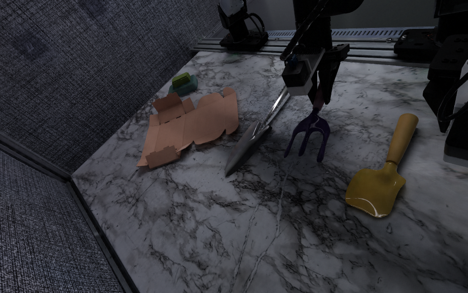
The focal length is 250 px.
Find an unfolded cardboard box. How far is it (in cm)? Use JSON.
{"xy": [202, 122], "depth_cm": 72.2}
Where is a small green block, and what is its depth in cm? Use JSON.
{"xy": [183, 76], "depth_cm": 85.2}
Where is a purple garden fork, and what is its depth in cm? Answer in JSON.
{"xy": [317, 123], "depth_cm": 44.6}
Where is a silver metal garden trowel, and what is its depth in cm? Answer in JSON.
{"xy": [236, 156], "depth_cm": 56.9}
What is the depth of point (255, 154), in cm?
56.8
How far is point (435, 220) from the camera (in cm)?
34.9
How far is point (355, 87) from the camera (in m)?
0.56
